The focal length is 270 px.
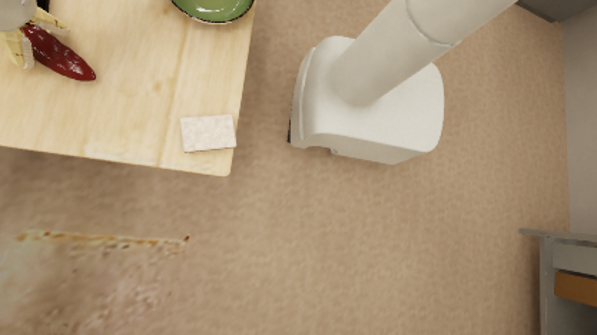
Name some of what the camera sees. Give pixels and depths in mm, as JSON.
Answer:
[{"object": "flat rectangular slab", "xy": [211, 128], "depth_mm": 552}]

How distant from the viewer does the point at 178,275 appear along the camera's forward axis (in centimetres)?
90.2

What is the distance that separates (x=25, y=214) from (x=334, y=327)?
1.100 metres

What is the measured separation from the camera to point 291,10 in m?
1.157

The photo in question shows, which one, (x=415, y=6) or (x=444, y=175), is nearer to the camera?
(x=415, y=6)

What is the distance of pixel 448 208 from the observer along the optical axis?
1.314 metres

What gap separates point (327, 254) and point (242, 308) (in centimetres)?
37.0

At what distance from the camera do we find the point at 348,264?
1.108 meters

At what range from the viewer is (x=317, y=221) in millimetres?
1085

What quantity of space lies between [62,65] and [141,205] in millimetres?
532

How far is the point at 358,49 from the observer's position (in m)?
0.655

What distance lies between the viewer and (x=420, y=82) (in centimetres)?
95.9

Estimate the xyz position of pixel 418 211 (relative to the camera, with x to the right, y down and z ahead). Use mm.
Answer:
(559, 202, 1254)

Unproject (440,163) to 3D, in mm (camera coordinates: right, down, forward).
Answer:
(701, -19, 1329)

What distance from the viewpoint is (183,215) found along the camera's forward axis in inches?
36.54

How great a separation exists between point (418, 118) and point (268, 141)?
0.559 m

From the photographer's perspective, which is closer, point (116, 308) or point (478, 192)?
point (116, 308)

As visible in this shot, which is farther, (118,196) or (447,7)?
(118,196)
